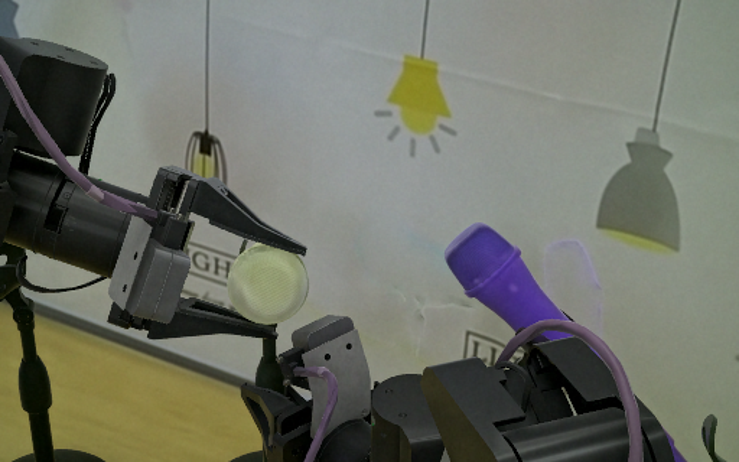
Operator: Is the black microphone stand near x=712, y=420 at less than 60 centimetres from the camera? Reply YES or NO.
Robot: NO.
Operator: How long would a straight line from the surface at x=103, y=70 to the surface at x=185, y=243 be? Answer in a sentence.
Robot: It comes to 12.4 centimetres.
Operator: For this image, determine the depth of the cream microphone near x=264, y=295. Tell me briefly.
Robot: Estimated at 86.6 centimetres.
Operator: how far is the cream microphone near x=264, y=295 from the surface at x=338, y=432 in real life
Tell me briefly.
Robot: Roughly 20.3 centimetres in a straight line.
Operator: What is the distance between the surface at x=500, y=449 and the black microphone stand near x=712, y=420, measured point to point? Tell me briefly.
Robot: Approximately 25.0 centimetres.
